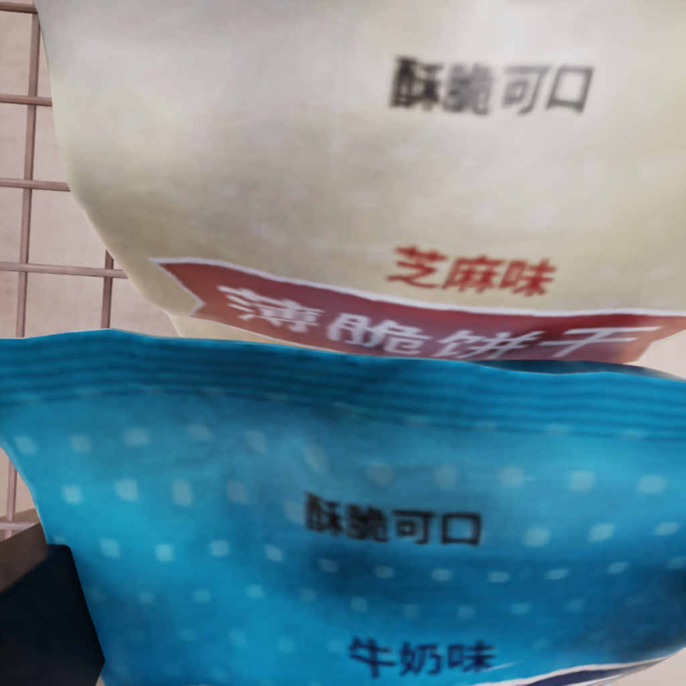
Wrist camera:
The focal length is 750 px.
> Given the metal shopping cart near (x=22, y=297) and pixel (x=398, y=482), return the one closer to the camera. Tell me briefly.
The closer one is pixel (x=398, y=482).
> Given pixel (x=534, y=382) and pixel (x=151, y=260), return the one closer to the camera. Tell me briefly.
The closer one is pixel (x=534, y=382).
> Give me the depth of pixel (x=136, y=631). A rough figure will do. Tell me briefly.
9 cm or so.
> For this image, determine the depth of pixel (x=494, y=125). A rough figure will do. Tell me briefly.
Roughly 7 cm.
> Let me know the depth of pixel (x=486, y=157). A rough figure will do. Tell me briefly.
Close to 8 cm.
> please estimate depth for pixel (x=147, y=532)
A rough figure will do. Tell me briefly.
Maybe 8 cm.
> Please compute the straight-line distance between pixel (x=534, y=382) and the metal shopping cart near (x=22, y=297). A rough figure will do. Tell me briefly.
approx 19 cm
> Compute the norm of the vector from pixel (x=151, y=260) to pixel (x=136, y=631). A rough figure will do. Tell me briefly.
It comes to 5 cm.
